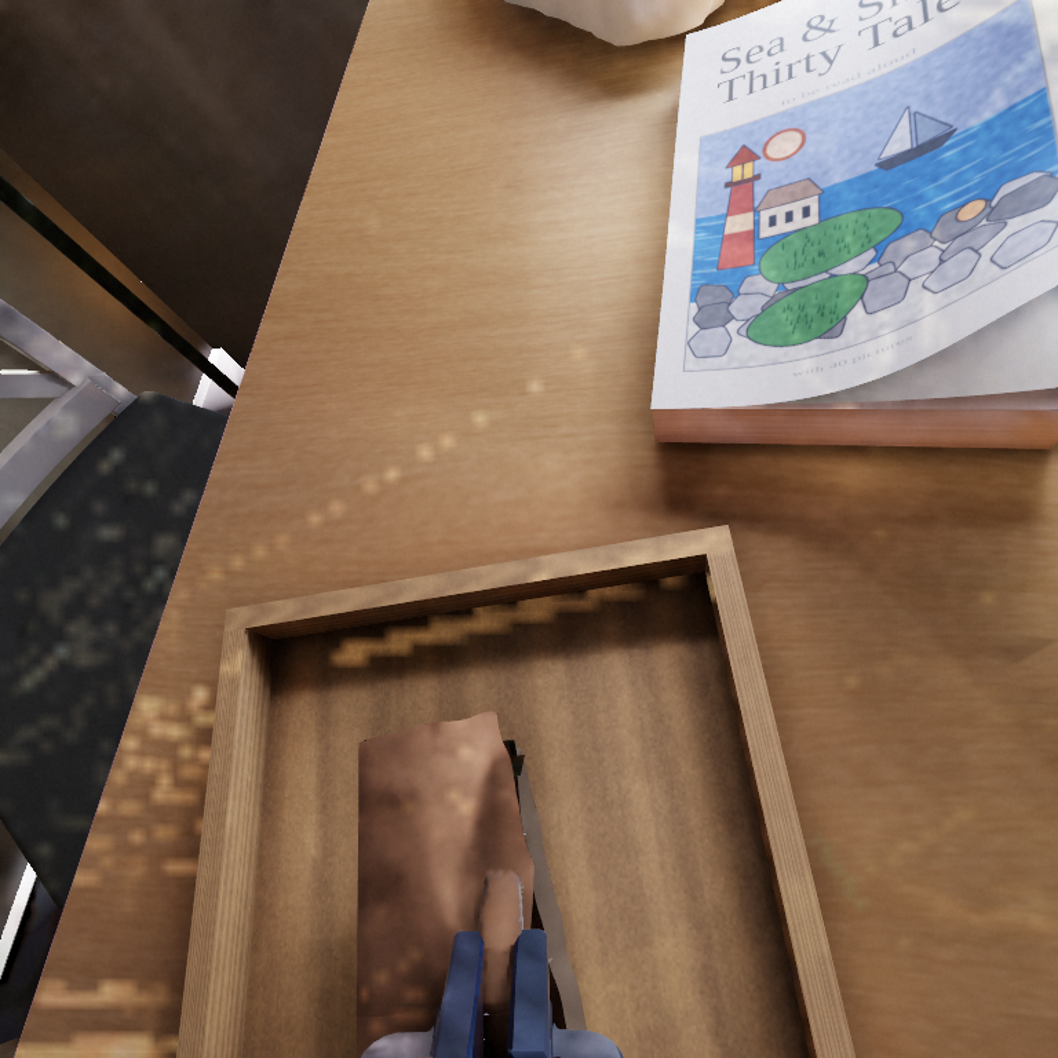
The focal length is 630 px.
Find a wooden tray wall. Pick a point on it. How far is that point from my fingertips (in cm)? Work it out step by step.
Where the fingertips would meet: at (502, 976), depth: about 13.8 cm
Wooden tray wall: at (225, 835), depth: about 18.8 cm
Ahead = object depth - fingertip depth = 18.8 - 13.8 = 5.0 cm
Right of the fingertips: about -8.5 cm
Down from the fingertips: about -0.6 cm
Distance = sqrt(ahead^2 + right^2 + down^2) = sqrt(5.0^2 + (-8.5)^2 + (-0.6)^2) = 9.9 cm
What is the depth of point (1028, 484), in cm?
19.8
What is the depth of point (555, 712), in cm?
19.6
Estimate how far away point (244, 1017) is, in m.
0.183
